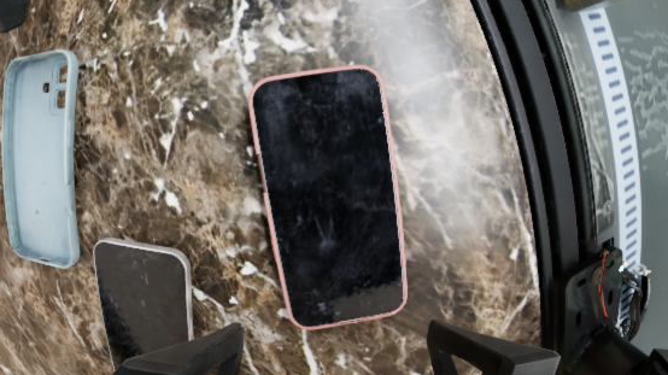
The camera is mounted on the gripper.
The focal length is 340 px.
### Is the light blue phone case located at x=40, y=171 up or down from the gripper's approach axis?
Up

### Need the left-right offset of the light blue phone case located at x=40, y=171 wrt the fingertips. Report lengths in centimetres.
Left 20.7 cm

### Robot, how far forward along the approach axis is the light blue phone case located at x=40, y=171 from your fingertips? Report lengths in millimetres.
About 39 mm

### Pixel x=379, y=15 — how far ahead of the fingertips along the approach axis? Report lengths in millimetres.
About 51 mm

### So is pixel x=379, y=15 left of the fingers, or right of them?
Right

